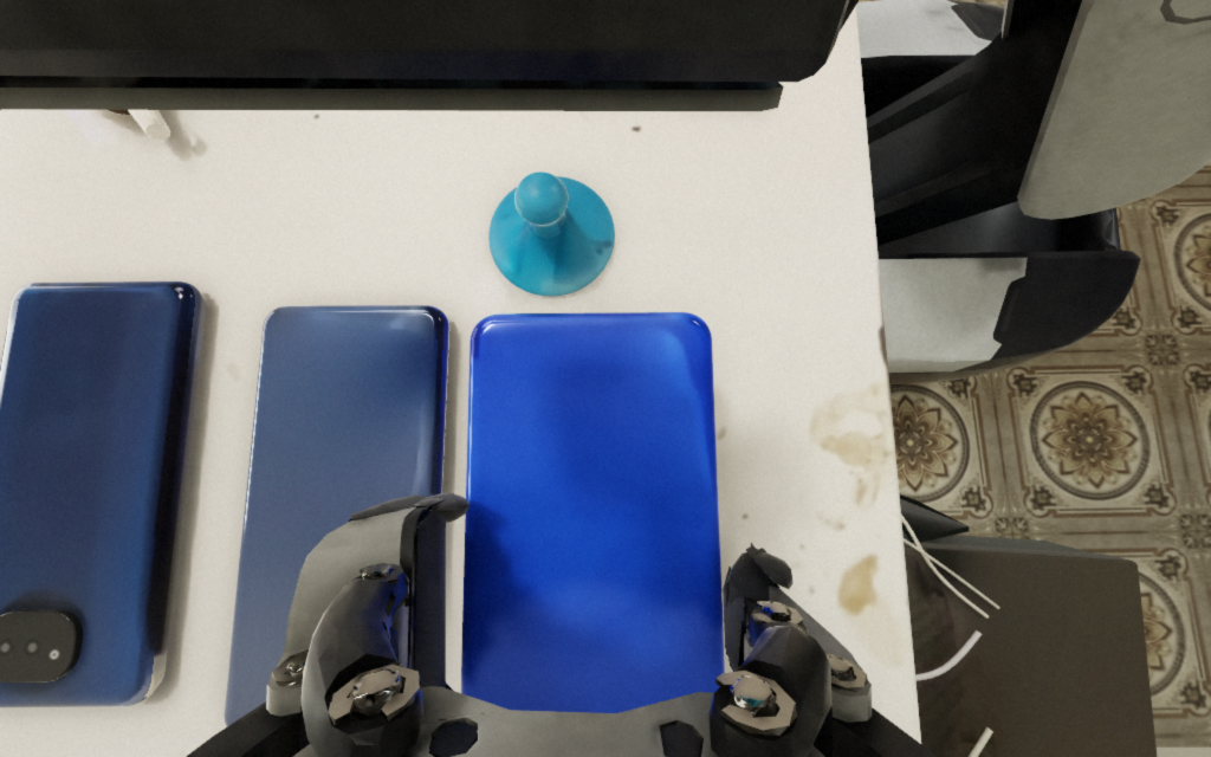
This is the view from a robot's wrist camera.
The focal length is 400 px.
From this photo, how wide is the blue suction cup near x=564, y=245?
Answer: My estimate is 5.6 centimeters.
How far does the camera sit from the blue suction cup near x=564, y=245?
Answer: The camera is 16.7 centimeters from the blue suction cup near x=564, y=245.
